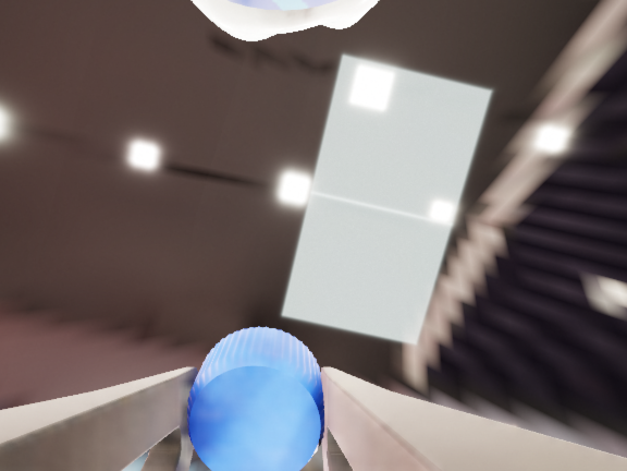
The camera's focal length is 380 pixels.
Find which of the point at 58,434 and the point at 187,391 lies farther from the camera. Answer: point at 187,391
the camera and the point at 157,376 less than 10 centimetres apart? (Y/N) Answer: Y.
From where this photo was taken, how far away is the point at 255,355? (Unit: cm) Just the number. Answer: 7.7
Taking 4.1 centimetres as the threshold, is the point at 154,450 beyond it from the camera? (Y/N) Answer: Y.
